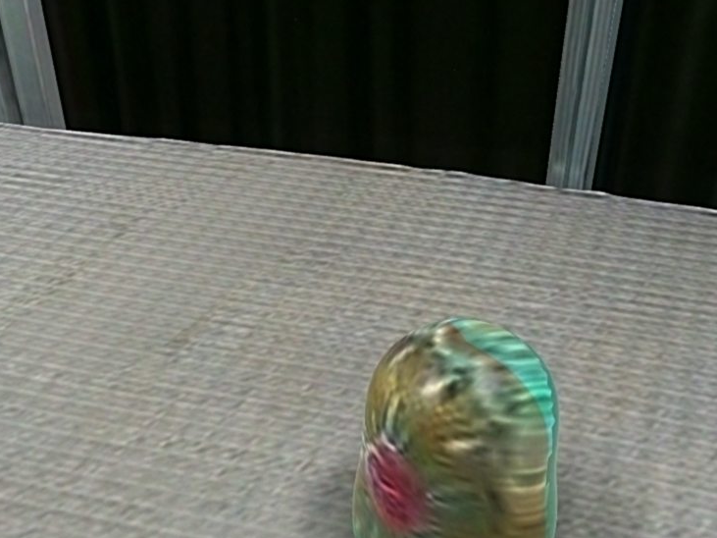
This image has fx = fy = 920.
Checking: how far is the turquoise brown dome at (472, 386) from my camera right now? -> Looks like 0.23 m.
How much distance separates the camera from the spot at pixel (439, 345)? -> Roughly 0.24 m.
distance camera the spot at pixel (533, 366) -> The camera is 0.24 m from the spot at pixel (533, 366).
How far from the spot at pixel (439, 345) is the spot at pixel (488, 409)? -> Roughly 0.02 m in a straight line.
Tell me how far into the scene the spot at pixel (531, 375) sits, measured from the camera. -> That's 0.24 m.
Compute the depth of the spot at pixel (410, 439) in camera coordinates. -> Around 0.23 m.
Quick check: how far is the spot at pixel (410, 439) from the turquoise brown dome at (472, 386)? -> Straight line: 0.02 m.
